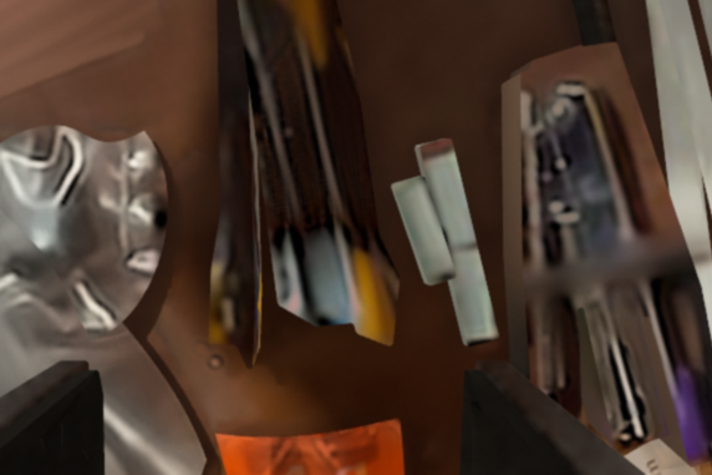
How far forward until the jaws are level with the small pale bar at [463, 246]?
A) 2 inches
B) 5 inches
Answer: A
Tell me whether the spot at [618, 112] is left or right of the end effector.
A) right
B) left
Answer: A
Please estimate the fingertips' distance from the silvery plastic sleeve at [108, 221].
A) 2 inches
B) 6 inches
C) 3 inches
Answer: C
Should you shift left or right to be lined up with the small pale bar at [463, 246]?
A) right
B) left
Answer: A
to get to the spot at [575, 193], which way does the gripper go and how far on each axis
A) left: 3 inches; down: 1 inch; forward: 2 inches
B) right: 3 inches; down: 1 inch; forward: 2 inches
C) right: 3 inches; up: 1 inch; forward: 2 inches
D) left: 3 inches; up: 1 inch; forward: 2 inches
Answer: C
